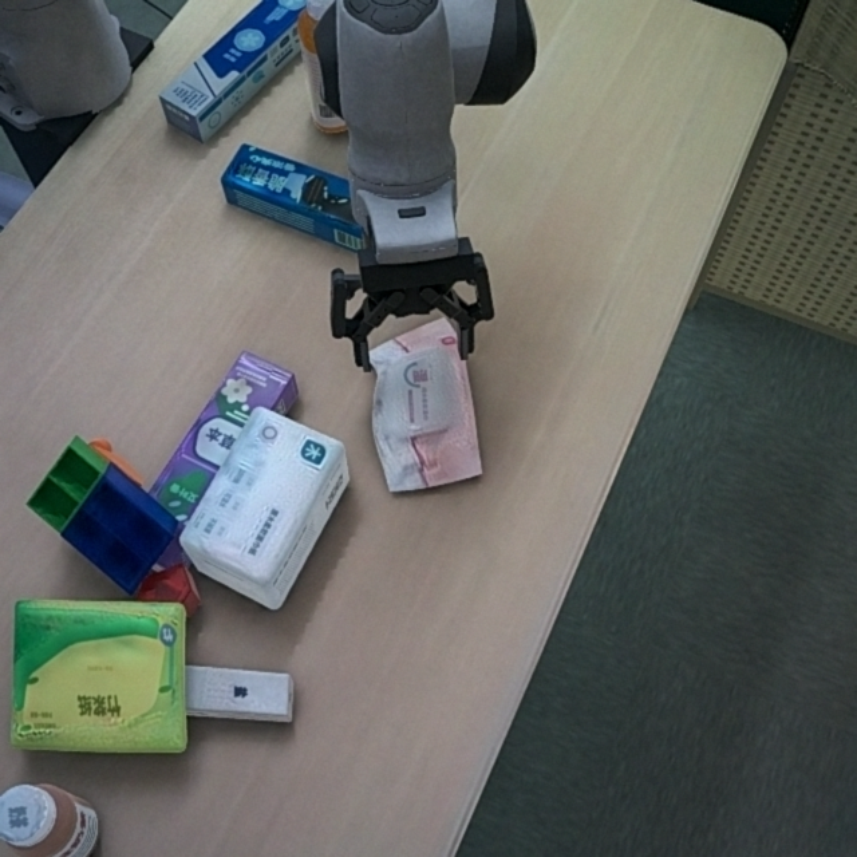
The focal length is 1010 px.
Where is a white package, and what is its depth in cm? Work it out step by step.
Pixel: (244, 686)
Opposite edges: (236, 718), (239, 669)
Span in pixels = √((239 - 236)² + (718 - 669)²) = 49 px
Actual span ≈ 4.1 cm
Depth = focal length · actual span / span in pixels = 1010 · 4.1 / 49 = 84.5 cm
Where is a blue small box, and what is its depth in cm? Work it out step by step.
Pixel: (299, 193)
Opposite edges: (287, 226), (310, 166)
Span in pixels = √((310 - 287)² + (226 - 166)²) = 64 px
Actual span ≈ 6.8 cm
Depth = focal length · actual span / span in pixels = 1010 · 6.8 / 64 = 107.3 cm
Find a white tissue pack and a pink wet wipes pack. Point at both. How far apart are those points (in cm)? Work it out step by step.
White tissue pack: pixel (285, 485), depth ≈ 87.1 cm
Pink wet wipes pack: pixel (429, 418), depth ≈ 95.5 cm
Difference in the image plane ≈ 13.7 cm
Depth difference = 95.5 - 87.1 = 8.4 cm
Distance = √(difference in the image plane² + depth difference²) = √(13.7² + 8.4²) = 16.1 cm
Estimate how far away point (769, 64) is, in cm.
119.3
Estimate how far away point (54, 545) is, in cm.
93.1
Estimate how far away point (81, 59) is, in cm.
109.7
